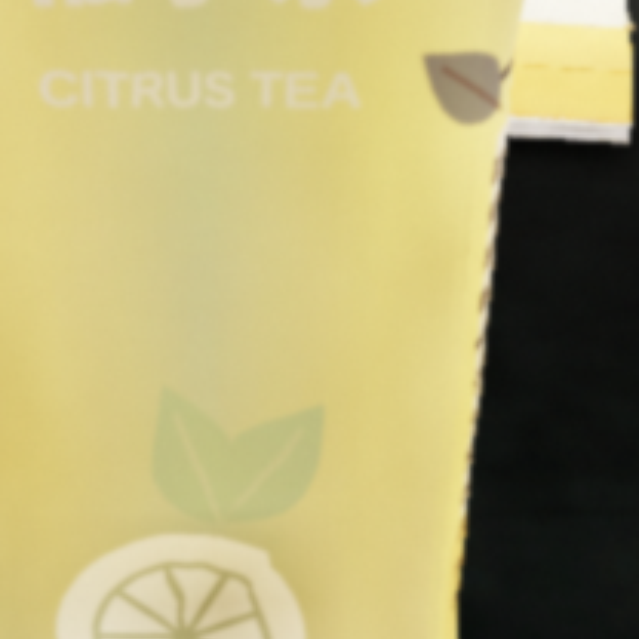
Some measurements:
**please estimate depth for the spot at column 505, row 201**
Estimated at 377 mm.

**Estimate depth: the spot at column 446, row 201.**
It's about 171 mm away.

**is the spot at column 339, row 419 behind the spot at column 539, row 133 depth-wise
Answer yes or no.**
no

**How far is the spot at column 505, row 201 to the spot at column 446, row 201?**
I get 208 mm.

